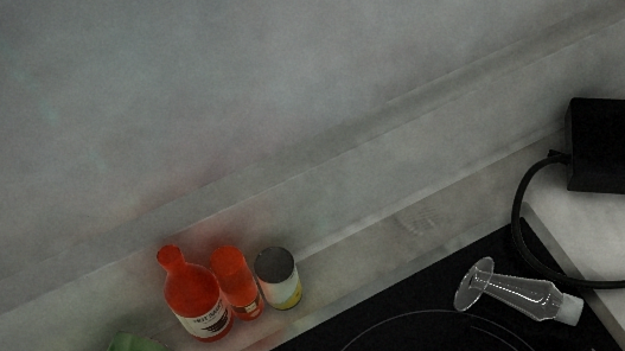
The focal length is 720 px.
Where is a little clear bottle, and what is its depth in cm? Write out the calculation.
Location: (530, 292)
Opposite edges: (460, 282), (576, 297)
Size in the image = sqrt((576 - 460)^2 + (297 - 282)^2) = 117 px
Physical size ≈ 8.1 cm
Depth = focal length * physical size / size in the image = 720 * 8.1 / 117 = 49.8 cm
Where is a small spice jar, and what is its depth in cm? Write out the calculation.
Location: (284, 280)
Opposite edges: (261, 285), (296, 271)
Size in the image = sqrt((296 - 261)^2 + (285 - 271)^2) = 38 px
Physical size ≈ 2.5 cm
Depth = focal length * physical size / size in the image = 720 * 2.5 / 38 = 47.4 cm
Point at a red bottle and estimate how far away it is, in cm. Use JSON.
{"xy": [196, 314], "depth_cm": 45.2}
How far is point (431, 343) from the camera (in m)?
0.50
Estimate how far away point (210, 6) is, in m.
0.33
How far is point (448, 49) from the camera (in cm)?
46.1
